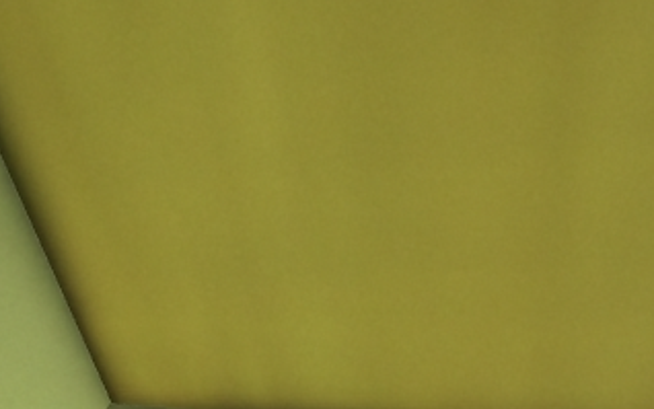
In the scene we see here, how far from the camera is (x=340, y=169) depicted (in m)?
0.171

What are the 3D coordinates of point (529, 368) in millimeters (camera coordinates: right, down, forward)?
(67, 58, 189)

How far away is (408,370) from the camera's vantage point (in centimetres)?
19.9

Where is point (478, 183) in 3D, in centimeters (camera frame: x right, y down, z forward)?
(4.2, -0.4, 16.6)

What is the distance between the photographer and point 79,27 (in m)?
0.166

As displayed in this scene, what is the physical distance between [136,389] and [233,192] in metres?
0.118

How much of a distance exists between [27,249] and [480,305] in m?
0.168

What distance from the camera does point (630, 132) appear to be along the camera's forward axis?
6.05 inches

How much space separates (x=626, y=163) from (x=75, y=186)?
17.4 centimetres

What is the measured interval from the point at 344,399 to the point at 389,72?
0.126 m

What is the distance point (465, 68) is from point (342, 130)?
0.119ft

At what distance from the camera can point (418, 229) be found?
0.175 metres

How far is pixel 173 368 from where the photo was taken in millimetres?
222

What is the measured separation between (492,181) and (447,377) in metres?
0.076

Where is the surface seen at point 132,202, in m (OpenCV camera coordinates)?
(-0.072, 0.000, 0.190)

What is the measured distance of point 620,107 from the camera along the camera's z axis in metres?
0.152

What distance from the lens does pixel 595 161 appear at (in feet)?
0.518

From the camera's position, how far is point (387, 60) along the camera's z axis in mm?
156
